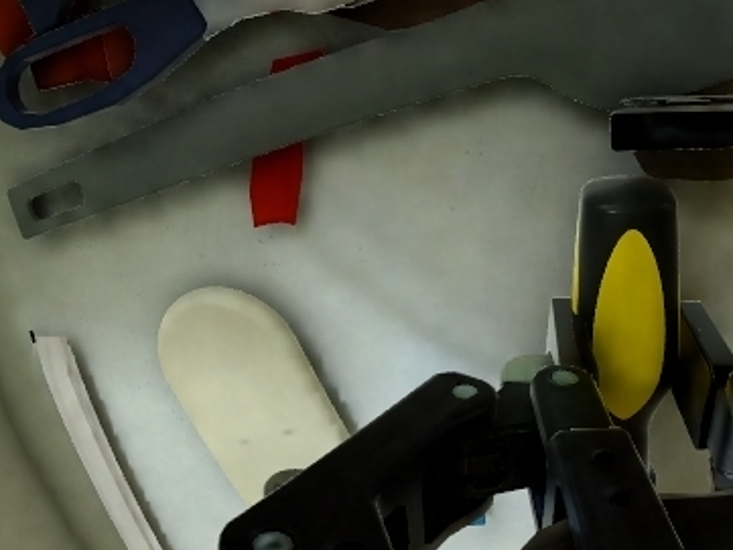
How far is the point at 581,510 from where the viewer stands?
7.9cm

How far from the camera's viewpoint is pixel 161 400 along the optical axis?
0.743 ft

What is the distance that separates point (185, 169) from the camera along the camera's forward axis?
18.3 centimetres

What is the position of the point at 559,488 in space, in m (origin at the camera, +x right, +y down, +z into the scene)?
(0.027, 0.033, 0.094)

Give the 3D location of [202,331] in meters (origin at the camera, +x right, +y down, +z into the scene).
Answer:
(-0.050, 0.018, 0.197)

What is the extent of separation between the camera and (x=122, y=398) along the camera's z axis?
0.23m

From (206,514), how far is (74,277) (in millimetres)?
102

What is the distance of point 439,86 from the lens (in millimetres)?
159

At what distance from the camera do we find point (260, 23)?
169 millimetres

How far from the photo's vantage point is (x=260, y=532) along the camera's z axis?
84mm

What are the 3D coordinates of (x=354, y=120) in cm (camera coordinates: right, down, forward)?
(-0.4, -3.9, 16.7)

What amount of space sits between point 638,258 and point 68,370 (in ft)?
0.64

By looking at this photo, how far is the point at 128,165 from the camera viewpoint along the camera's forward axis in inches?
7.33

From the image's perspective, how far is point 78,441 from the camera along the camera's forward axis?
0.24 meters

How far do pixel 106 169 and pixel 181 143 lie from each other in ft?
0.09
